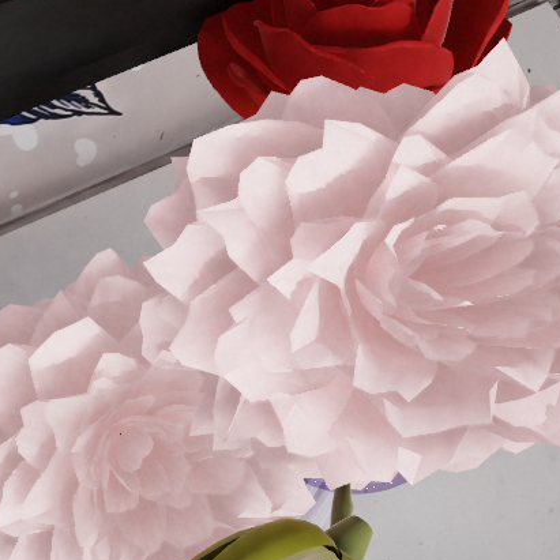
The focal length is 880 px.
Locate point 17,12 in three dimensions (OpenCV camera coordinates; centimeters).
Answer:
(-6.5, -6.5, 21.8)

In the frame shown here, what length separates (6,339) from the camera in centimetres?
18.1

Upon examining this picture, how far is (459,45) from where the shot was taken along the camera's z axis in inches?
10.74

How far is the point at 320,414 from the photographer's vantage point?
14.2 cm

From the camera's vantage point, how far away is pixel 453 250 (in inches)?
6.12

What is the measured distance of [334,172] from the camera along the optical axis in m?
0.14

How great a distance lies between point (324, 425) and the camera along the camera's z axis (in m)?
0.14

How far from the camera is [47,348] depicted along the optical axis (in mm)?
157

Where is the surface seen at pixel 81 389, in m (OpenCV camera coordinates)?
(-0.041, 0.022, 0.177)

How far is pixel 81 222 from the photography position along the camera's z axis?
0.61 metres

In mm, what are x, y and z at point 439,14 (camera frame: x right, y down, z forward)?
(39, -66, 243)

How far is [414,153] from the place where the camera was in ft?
0.46
